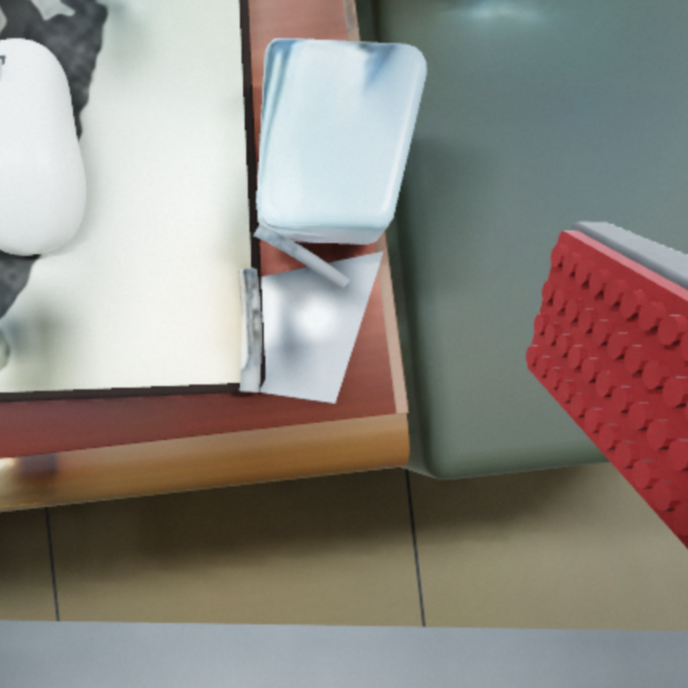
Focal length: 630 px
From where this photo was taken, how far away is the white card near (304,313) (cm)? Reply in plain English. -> From the viewpoint of this photo, the white card near (304,313) is 32.0 centimetres away.
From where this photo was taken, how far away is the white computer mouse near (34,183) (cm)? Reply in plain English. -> From the viewpoint of this photo, the white computer mouse near (34,183) is 27.5 centimetres away.
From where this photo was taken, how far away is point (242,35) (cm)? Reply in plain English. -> From the viewpoint of this photo, point (242,35) is 33.1 centimetres away.
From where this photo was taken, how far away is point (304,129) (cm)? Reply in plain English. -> From the viewpoint of this photo, point (304,129) is 29.1 centimetres away.
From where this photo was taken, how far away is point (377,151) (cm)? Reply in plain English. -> From the viewpoint of this photo, point (377,151) is 29.5 centimetres away.
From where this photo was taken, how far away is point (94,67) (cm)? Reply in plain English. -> From the viewpoint of this photo, point (94,67) is 31.7 centimetres away.
